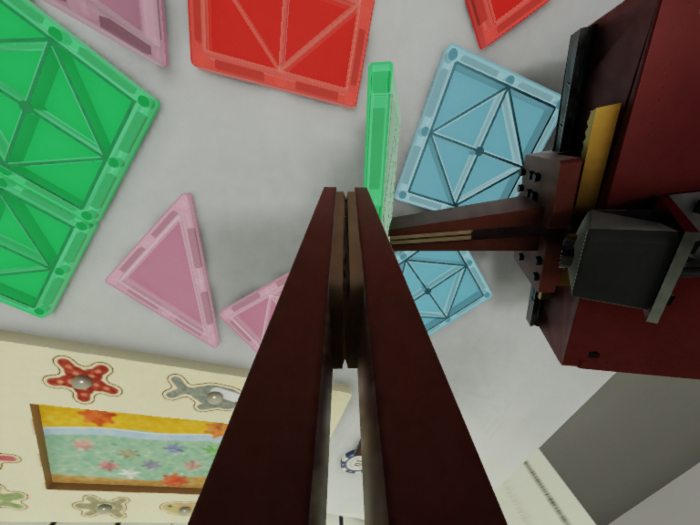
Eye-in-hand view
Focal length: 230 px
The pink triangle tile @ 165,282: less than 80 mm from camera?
Nope.
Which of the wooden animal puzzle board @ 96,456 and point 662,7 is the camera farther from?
The wooden animal puzzle board @ 96,456.
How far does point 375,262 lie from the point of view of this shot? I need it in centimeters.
3.5 cm.
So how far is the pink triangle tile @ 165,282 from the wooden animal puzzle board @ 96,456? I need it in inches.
7.6 in.
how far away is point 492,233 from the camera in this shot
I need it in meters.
0.112 m.
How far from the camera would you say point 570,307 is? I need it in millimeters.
108 mm.
